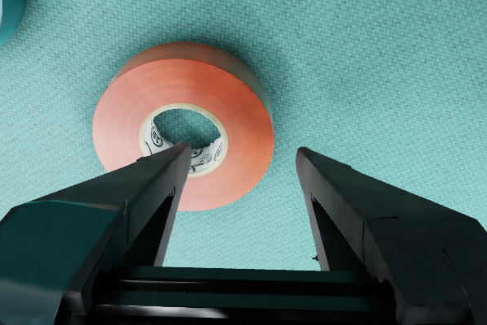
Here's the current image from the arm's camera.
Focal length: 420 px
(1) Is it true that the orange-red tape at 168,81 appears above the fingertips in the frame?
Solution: Yes.
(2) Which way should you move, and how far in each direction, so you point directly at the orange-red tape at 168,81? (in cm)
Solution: Lining up the fingers on the orange-red tape at 168,81 means moving them 2.9 cm left and 2.8 cm up.
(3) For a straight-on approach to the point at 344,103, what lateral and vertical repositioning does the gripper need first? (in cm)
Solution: Aiming the tool tip at the point at 344,103 without moving forward requires 4.4 cm right and 0.8 cm up.
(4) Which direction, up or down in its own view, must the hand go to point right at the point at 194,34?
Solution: Per the wrist feed, pointing the jaws at the point at 194,34 needs a move up.
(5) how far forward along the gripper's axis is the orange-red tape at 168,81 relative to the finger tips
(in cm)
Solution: Along the tool axis, the orange-red tape at 168,81 sits beyond the tool tip by 0.6 cm.
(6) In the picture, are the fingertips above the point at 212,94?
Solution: No.
